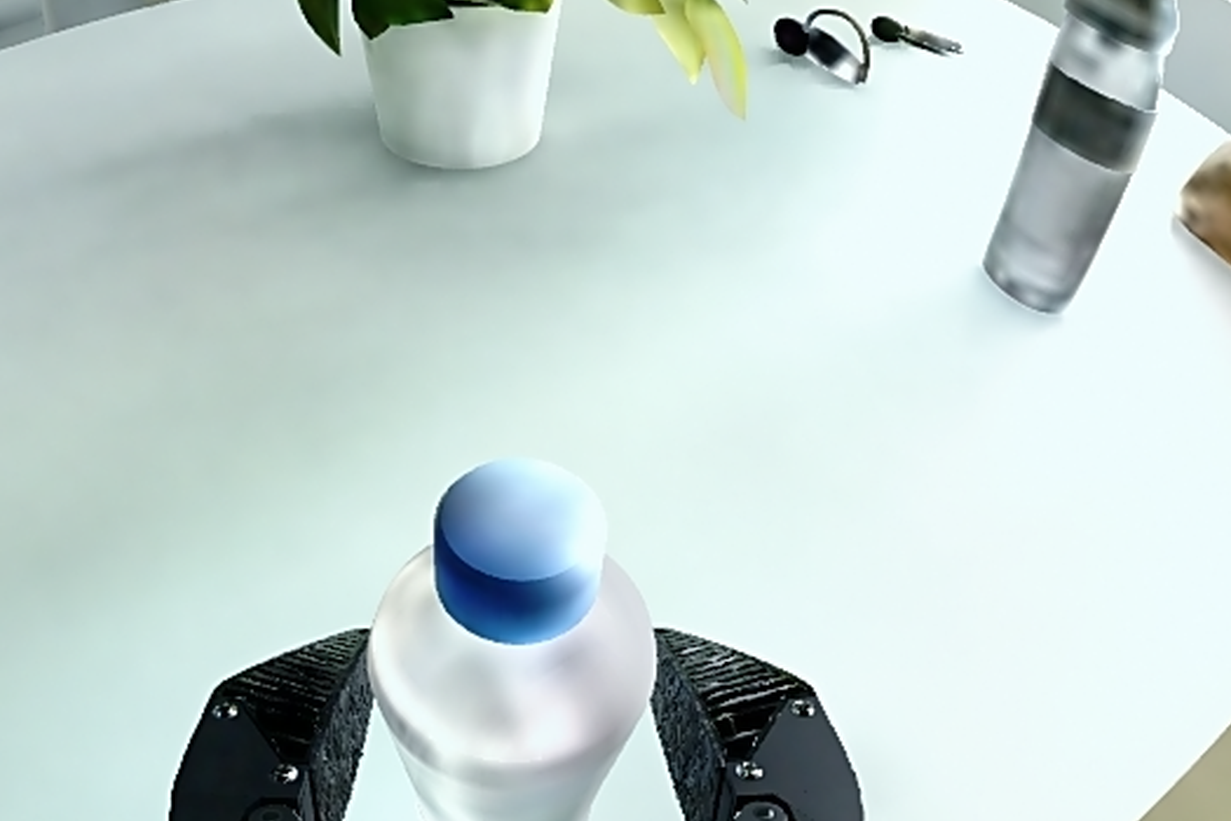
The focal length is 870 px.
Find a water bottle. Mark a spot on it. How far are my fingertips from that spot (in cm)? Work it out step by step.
Where the fingertips would meet: at (511, 631), depth ~ 22.0 cm
Water bottle: at (502, 740), depth ~ 16.7 cm
Forward = object depth - fingertip depth = 16.7 - 22.0 = -5.3 cm
Right of the fingertips ~ -0.2 cm
Down from the fingertips ~ 1.4 cm
Straight-line distance = sqrt(forward**2 + right**2 + down**2) = sqrt((-5.3)**2 + (-0.2)**2 + 1.4**2) = 5.5 cm
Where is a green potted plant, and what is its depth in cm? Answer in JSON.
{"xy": [472, 73], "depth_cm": 52.5}
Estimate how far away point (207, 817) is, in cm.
13.0
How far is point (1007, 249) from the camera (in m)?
0.490
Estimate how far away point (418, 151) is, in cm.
58.6
